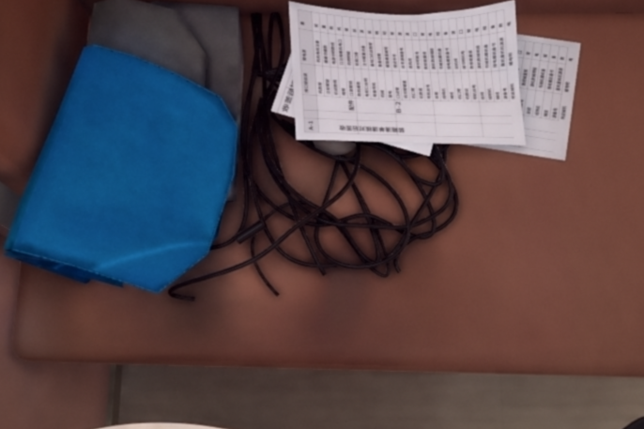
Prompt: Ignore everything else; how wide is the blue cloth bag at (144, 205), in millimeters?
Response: 239 mm

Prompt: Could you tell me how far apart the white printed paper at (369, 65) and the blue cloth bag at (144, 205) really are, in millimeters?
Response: 354 mm

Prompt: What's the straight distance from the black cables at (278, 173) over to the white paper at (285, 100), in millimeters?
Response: 97 mm

